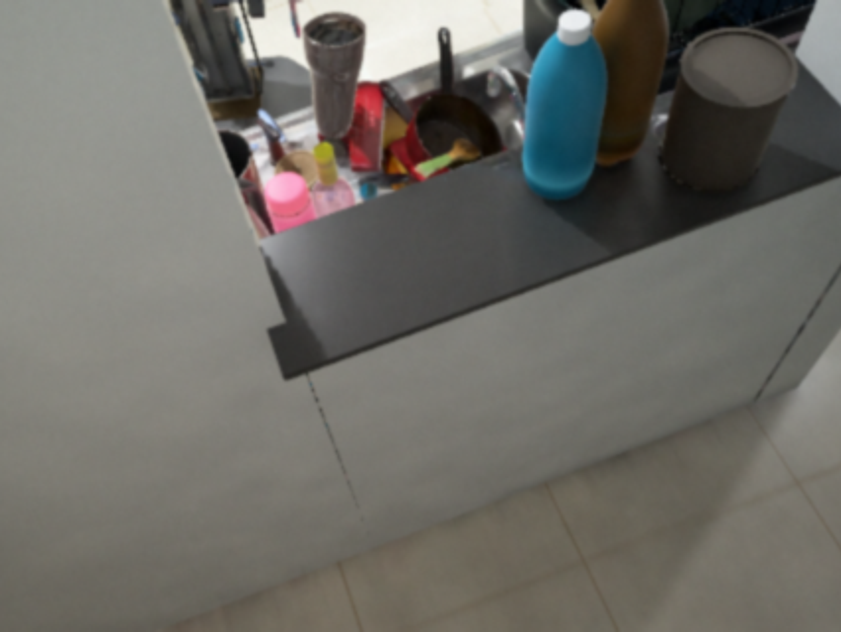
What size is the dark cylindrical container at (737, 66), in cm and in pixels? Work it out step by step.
Actual size ≈ 22.6 cm
Opposite edges: (687, 189), (755, 30)
Apparent size = √((755 − 687)² + (189 − 30)²) = 173 px
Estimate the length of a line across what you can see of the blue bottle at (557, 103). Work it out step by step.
Actual size ≈ 9.8 cm
Opposite edges: (527, 100), (603, 108)
Apparent size = √((603 − 527)² + (108 − 100)²) = 76 px
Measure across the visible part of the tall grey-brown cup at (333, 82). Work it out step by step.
Actual size ≈ 23.4 cm
Opposite edges: (333, 11), (333, 137)
Apparent size = 137 − 11 = 126 px
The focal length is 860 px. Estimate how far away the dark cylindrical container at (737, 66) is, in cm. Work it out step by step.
Depth = focal length × actual size / apparent size = 860 × 22.6 / 173 = 112.3 cm
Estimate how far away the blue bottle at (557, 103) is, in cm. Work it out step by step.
Depth = focal length × actual size / apparent size = 860 × 9.8 / 76 = 110.9 cm
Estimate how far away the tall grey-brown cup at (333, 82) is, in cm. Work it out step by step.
Depth = focal length × actual size / apparent size = 860 × 23.4 / 126 = 159.7 cm
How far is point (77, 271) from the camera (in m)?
1.00
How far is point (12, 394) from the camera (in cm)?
115.9
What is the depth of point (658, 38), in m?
1.08
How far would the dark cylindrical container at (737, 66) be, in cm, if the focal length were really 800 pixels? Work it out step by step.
Depth = focal length × actual size / apparent size = 800 × 22.6 / 173 = 104.5 cm
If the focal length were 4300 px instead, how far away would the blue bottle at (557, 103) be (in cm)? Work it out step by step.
Depth = focal length × actual size / apparent size = 4300 × 9.8 / 76 = 554.5 cm
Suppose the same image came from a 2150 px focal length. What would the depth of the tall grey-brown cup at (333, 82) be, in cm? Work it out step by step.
Depth = focal length × actual size / apparent size = 2150 × 23.4 / 126 = 399.3 cm
